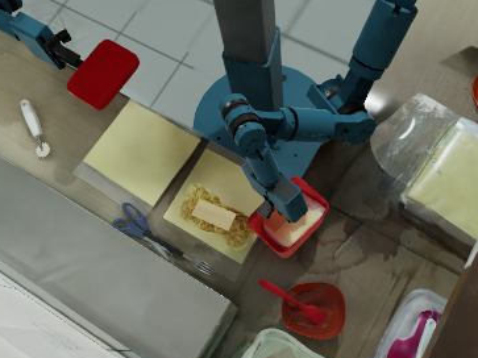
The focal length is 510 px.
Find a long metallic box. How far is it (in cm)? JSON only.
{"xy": [41, 244], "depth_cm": 109.1}
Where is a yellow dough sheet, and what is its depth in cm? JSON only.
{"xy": [152, 158], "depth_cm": 131.7}
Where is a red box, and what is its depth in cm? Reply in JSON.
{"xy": [254, 220], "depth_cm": 115.9}
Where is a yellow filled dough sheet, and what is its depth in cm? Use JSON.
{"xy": [241, 195], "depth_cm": 126.9}
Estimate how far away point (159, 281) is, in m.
1.05
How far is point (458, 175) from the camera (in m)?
1.18
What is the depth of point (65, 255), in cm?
107.9
